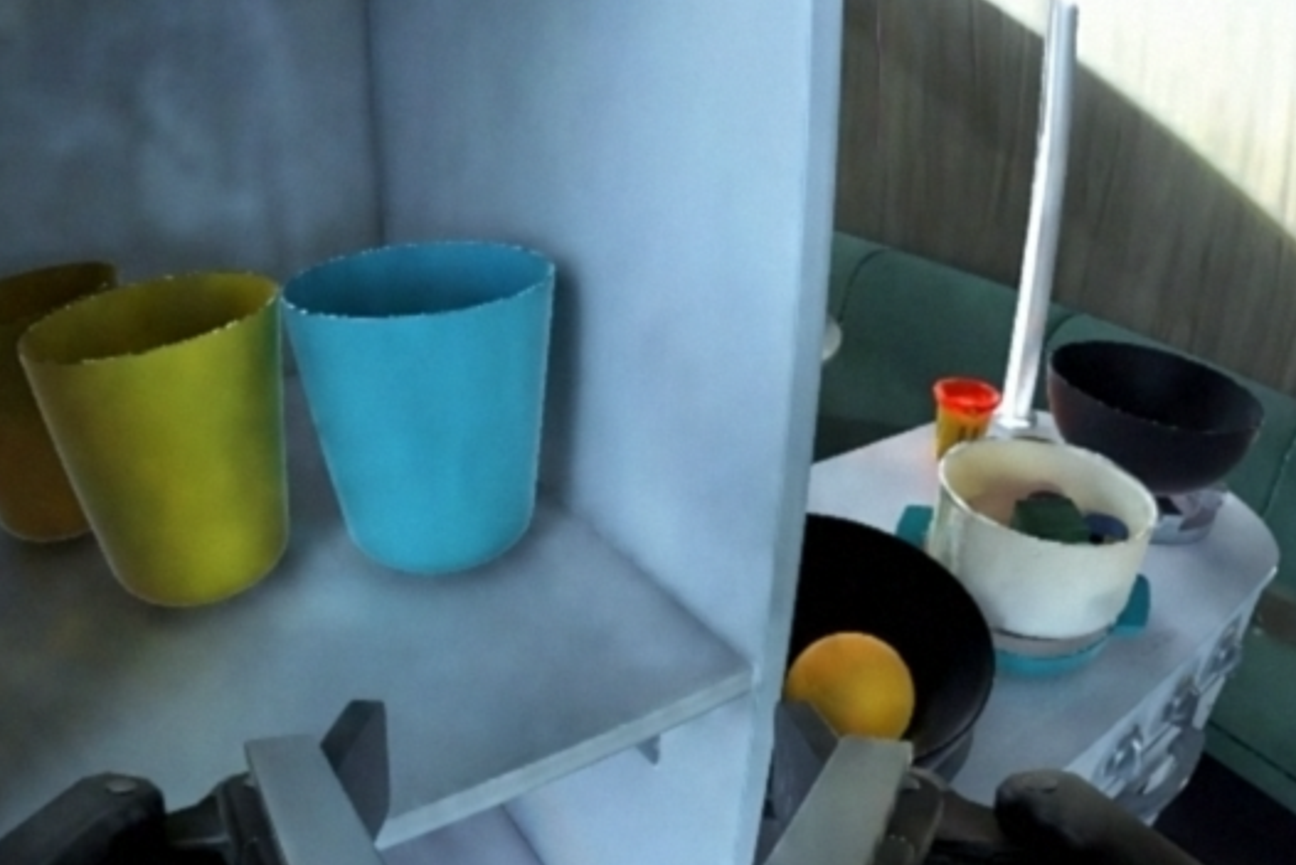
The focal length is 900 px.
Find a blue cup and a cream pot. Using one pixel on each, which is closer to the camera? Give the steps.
Blue cup: pixel (457, 351), depth ~ 21.7 cm
Cream pot: pixel (1077, 592), depth ~ 39.6 cm
Comparison: 21.7 < 39.6
Answer: blue cup
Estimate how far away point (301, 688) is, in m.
0.216
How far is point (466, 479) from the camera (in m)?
0.239
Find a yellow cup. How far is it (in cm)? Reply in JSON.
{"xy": [149, 395], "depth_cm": 20.2}
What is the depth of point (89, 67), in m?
0.303
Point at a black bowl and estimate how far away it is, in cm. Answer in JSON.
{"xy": [1186, 417], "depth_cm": 60.0}
